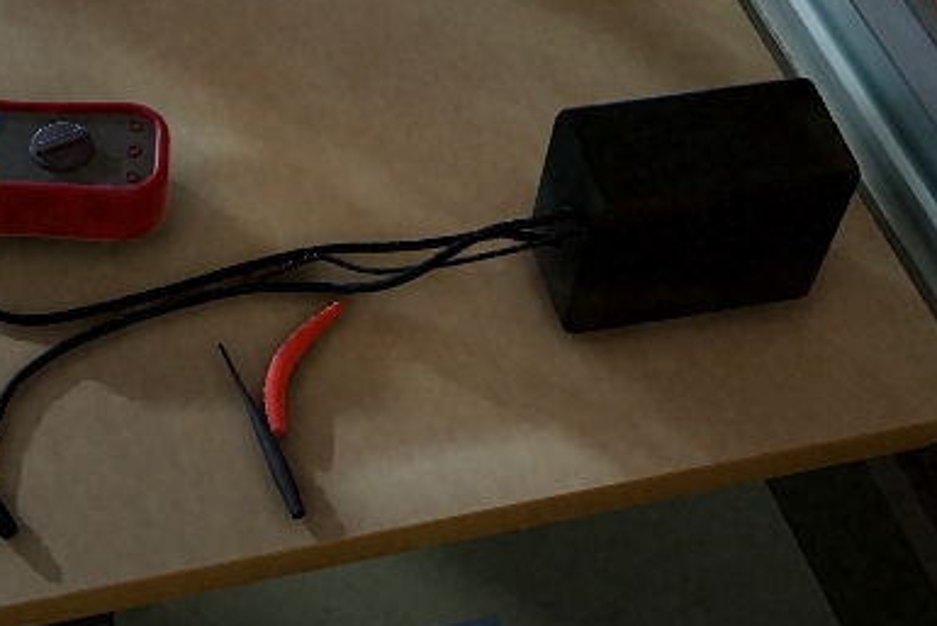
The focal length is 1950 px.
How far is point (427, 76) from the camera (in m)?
1.130
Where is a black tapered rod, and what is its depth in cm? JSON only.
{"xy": [281, 478], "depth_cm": 93.6}
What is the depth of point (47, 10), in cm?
114.0
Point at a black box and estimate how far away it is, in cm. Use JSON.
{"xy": [714, 215], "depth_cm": 95.9}
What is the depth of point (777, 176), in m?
0.960
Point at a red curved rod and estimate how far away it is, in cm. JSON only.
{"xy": [281, 366], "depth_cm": 97.7}
